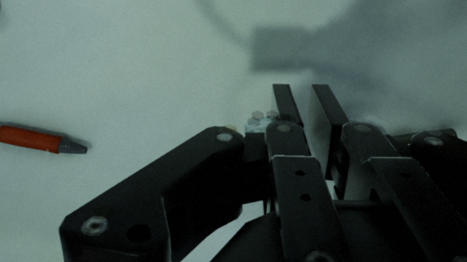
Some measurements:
How much lateral travel brings the tool tip in line with point [162, 29]? Report lengths in millimeters.

left 68 millimeters

left/right distance from the fingertips to point [120, 172]
Report lengths in millimeters.

left 100 millimeters

Would the hand remain short of point [120, 172] following a 200 millimeters forward move along its axis? Return a boolean.

false

Determine the axial distance between the fingertips and point [162, 29]. Report lengths in millimeters.

roughly 76 millimeters

